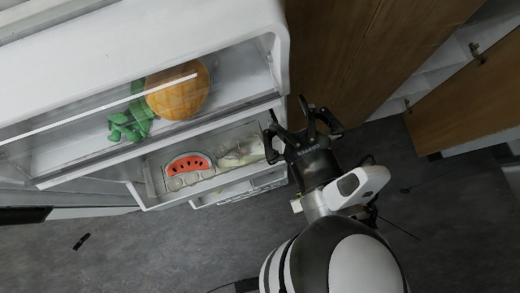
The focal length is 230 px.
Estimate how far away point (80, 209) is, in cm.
120.2
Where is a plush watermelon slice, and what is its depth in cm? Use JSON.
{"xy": [175, 168], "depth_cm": 62.5}
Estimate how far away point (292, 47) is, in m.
0.629
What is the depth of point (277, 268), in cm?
23.8
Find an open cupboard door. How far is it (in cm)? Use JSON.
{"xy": [493, 85], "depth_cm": 101.3}
